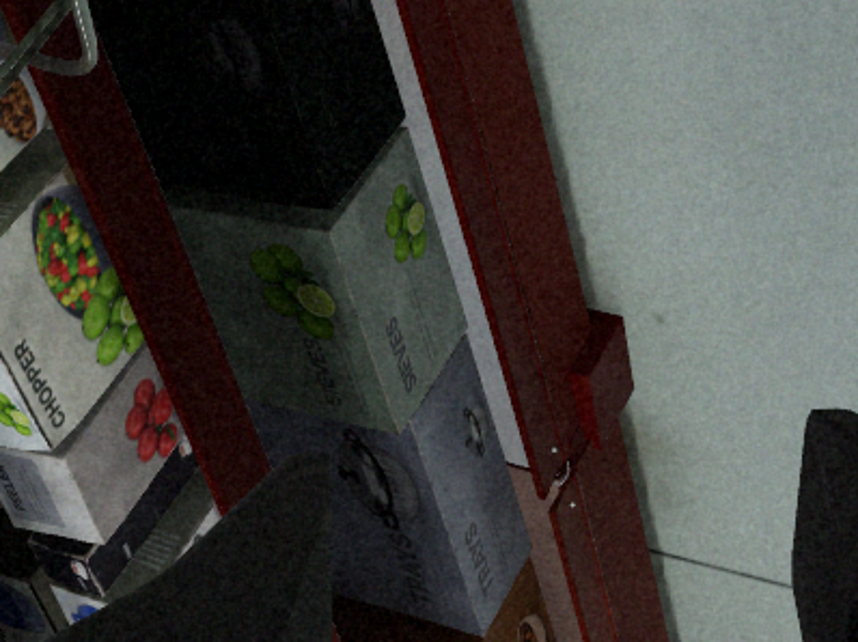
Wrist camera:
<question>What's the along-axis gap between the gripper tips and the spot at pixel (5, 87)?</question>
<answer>Around 382mm forward.</answer>
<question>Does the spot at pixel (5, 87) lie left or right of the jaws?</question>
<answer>Hmm, left.</answer>
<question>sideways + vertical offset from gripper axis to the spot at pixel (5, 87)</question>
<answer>It's 115mm left and 116mm down.</answer>
